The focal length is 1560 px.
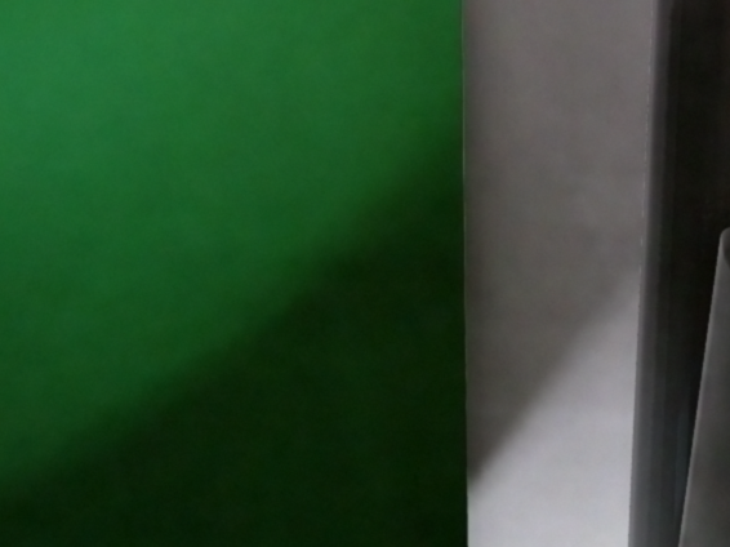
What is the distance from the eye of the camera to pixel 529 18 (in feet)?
0.317

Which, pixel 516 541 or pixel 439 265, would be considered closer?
pixel 439 265

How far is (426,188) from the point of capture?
58mm

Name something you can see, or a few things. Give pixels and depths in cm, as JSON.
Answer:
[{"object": "green block", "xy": [230, 343], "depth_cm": 5.7}]

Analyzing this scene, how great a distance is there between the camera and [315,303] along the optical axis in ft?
0.189

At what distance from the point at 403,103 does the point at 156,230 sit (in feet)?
0.034

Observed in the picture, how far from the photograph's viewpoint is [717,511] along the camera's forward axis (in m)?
0.067

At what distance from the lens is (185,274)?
58 millimetres

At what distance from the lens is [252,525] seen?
0.057 metres

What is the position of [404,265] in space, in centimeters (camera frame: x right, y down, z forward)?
(0.1, 0.0, 5.8)

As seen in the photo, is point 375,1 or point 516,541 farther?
point 516,541

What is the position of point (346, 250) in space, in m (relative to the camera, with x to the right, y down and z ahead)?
(-0.001, -0.001, 0.058)

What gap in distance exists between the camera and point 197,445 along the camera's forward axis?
0.057 meters

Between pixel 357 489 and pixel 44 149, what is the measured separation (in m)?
0.017

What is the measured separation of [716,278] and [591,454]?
0.088 ft

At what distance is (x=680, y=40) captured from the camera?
0.093m
